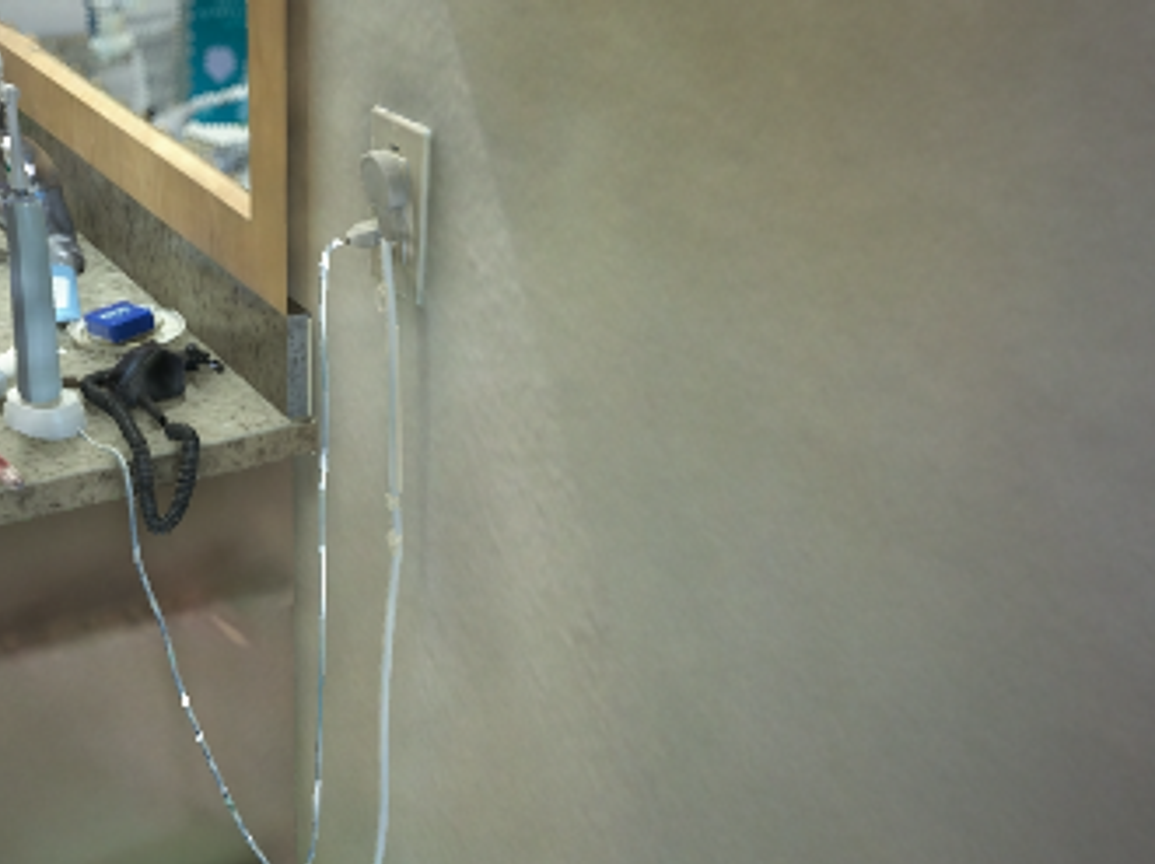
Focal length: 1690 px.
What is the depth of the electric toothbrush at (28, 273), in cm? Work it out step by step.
Actual size ≈ 15.5 cm
Opposite edges: (21, 189), (41, 401)
Apparent size = sqrt((41 - 21)^2 + (401 - 189)^2) = 213 px
Distance = focal length * actual size / apparent size = 1690 * 15.5 / 213 = 123.0 cm
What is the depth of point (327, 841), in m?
1.437
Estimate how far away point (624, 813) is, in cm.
99.6
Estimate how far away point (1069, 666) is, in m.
0.671
